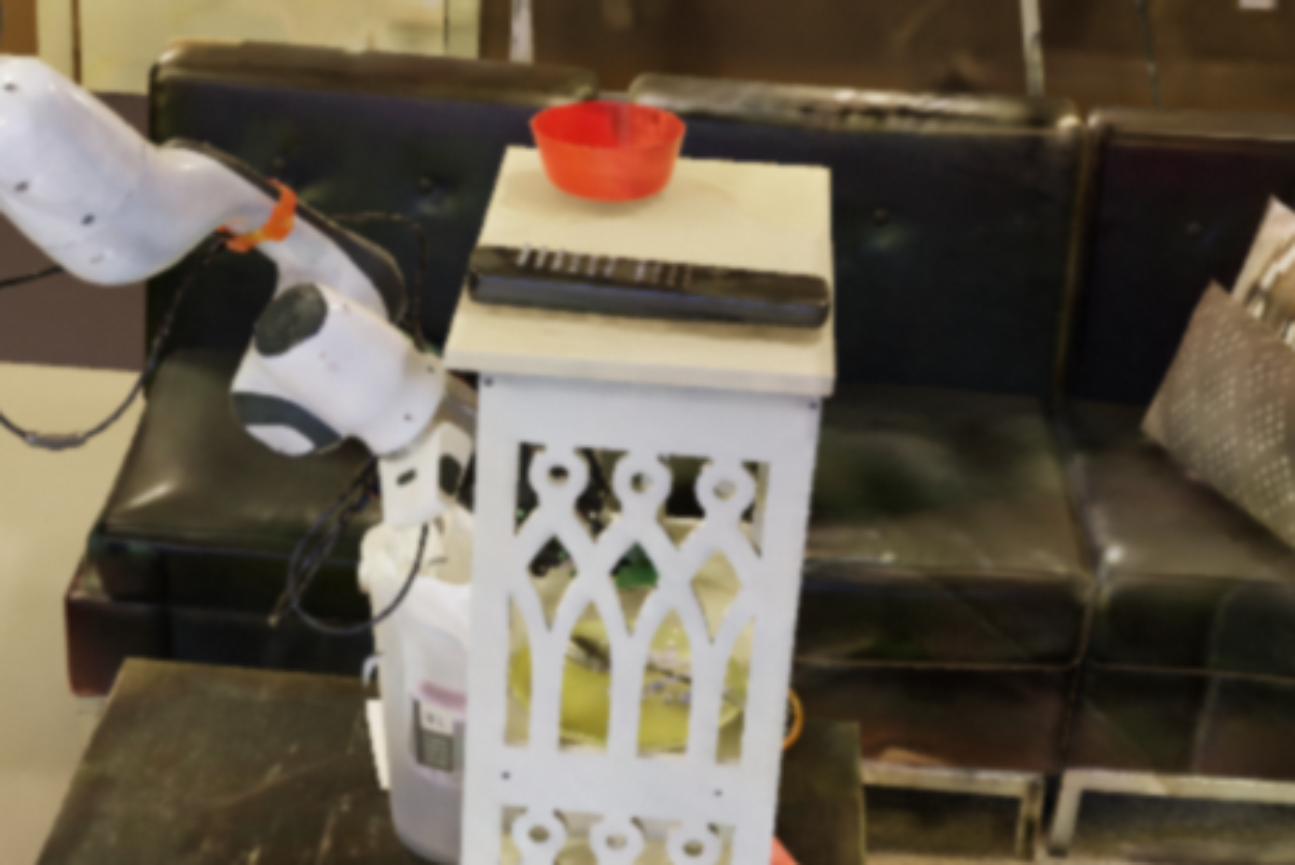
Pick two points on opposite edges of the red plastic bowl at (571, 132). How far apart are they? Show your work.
Actual size: about 10.8 cm
Edges: (539, 151), (678, 151)
Apparent size = 678 - 539 = 139 px
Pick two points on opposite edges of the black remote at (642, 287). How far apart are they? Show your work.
Actual size: about 25.3 cm
Edges: (467, 271), (830, 306)
Apparent size = sqrt((830 - 467)^2 + (306 - 271)^2) = 365 px
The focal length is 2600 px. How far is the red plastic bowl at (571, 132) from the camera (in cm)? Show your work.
Depth = focal length * actual size / apparent size = 2600 * 10.8 / 139 = 202.0 cm
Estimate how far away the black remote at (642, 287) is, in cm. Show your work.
Depth = focal length * actual size / apparent size = 2600 * 25.3 / 365 = 180.2 cm
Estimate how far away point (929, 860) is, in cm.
326.0
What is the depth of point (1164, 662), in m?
3.125
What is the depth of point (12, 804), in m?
3.272
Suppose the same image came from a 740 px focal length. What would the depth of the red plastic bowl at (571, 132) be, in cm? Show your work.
Depth = focal length * actual size / apparent size = 740 * 10.8 / 139 = 57.5 cm
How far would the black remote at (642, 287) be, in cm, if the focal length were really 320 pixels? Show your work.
Depth = focal length * actual size / apparent size = 320 * 25.3 / 365 = 22.2 cm
